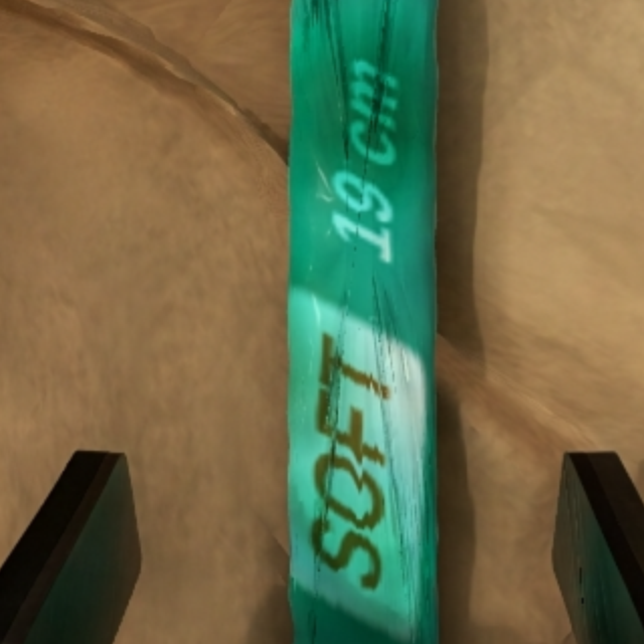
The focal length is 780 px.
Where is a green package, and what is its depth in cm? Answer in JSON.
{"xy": [391, 23], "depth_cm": 14.7}
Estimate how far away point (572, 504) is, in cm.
10.8
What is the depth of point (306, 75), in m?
0.15
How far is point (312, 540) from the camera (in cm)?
14.5
